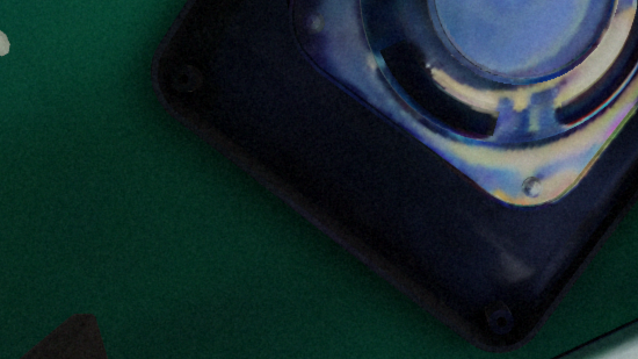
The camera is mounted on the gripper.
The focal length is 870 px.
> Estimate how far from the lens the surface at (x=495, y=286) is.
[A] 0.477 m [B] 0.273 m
[B] 0.273 m
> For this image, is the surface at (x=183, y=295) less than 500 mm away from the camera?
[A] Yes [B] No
[A] Yes
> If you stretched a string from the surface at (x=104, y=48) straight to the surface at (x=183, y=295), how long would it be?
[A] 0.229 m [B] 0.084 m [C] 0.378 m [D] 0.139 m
[B] 0.084 m
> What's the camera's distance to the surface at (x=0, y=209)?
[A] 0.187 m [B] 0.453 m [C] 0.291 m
[C] 0.291 m
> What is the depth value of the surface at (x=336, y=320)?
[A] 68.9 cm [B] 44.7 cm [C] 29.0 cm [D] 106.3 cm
[C] 29.0 cm
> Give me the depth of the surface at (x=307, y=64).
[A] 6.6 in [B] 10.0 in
[B] 10.0 in
